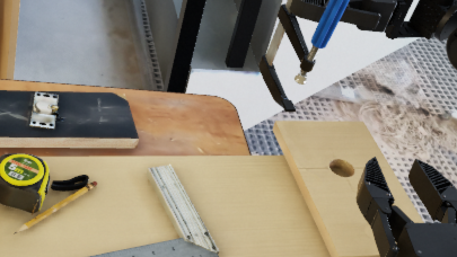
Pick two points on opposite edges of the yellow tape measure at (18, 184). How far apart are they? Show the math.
Actual size ≈ 6.9 cm
Edge pixels: (11, 207), (28, 154)
Size in the image = √((28 - 11)² + (207 - 154)²) = 56 px
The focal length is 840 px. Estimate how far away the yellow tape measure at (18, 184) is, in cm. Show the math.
Depth = focal length · actual size / size in the image = 840 · 6.9 / 56 = 103.5 cm
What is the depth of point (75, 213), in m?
1.037
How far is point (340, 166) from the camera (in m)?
1.176
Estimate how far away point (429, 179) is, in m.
0.838
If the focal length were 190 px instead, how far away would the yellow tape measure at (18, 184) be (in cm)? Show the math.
Depth = focal length · actual size / size in the image = 190 · 6.9 / 56 = 23.4 cm
